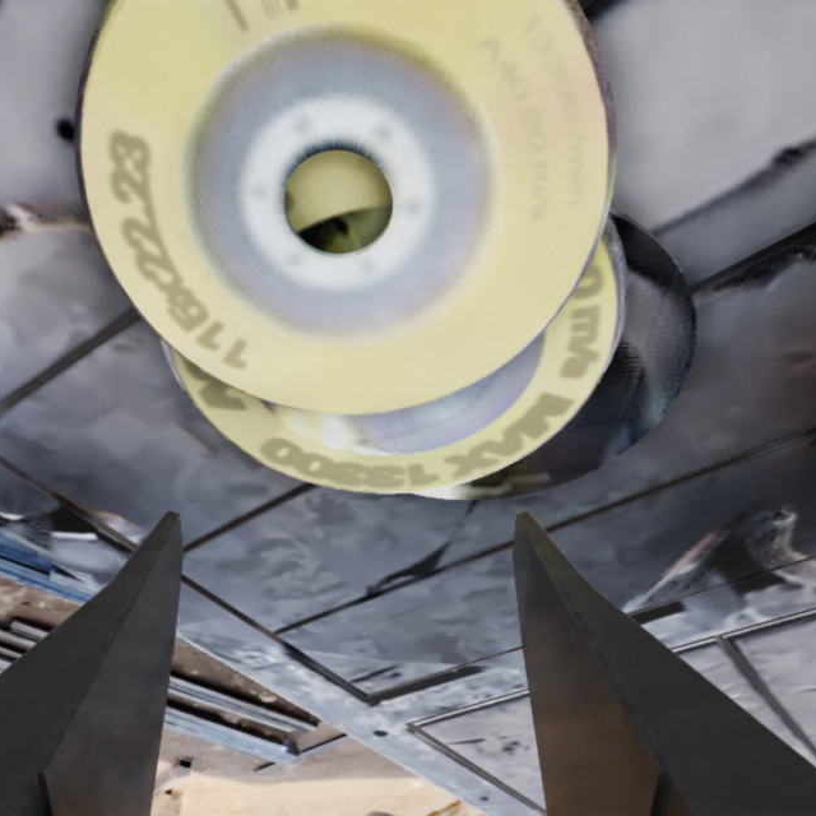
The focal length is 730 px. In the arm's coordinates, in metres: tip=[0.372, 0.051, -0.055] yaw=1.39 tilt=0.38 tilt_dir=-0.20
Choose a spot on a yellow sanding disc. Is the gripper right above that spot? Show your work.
Yellow sanding disc: pixel (506, 253)
Spot straight below the gripper: (347, 429)
Gap right in the image ≈ 0.032 m
Gap up in the image ≈ 0.053 m
Image right, in the arm's axes = (cos(yaw), sin(yaw)) = (cos(1.39), sin(1.39)) = (0.180, 0.984)
Image up, in the arm's axes = (-sin(yaw), cos(yaw)) = (-0.984, 0.180)
Move = gap right × image right + gap up × image up = 0.032 × (0.180, 0.984) + 0.053 × (-0.984, 0.180) = (-0.046, 0.041) m
Goal = tip + move = (0.372, 0.051) + (-0.046, 0.041) = (0.326, 0.092) m
Distance to move = √((-0.046)² + 0.041²) = 0.062 m
Lined up (within 0.02 m)? 0.062 ≥ 0.02, so no
